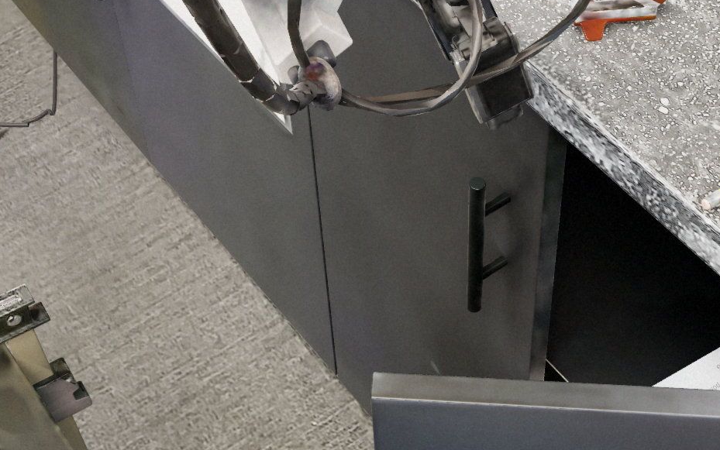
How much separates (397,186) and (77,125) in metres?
0.94

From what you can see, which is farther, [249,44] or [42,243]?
[42,243]

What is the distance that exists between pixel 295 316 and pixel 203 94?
11.49 inches

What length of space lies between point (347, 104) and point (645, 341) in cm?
60.2

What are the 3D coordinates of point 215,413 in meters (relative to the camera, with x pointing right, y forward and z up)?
(-0.174, 1.787, -0.227)

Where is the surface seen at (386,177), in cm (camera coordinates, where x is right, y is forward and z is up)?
(2.2, 126.5, 4.0)

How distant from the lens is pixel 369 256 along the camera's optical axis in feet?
4.59

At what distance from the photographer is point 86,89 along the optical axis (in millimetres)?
2127

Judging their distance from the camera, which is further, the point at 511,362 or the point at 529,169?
the point at 511,362

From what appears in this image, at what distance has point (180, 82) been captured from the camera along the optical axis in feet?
5.32

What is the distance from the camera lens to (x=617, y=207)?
134.3 centimetres

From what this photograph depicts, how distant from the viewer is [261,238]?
166.3 cm

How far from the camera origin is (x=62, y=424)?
102.8 centimetres

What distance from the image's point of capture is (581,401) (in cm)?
82.9

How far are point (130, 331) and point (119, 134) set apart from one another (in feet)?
1.10

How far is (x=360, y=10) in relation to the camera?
1.14 m

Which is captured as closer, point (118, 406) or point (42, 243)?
point (118, 406)
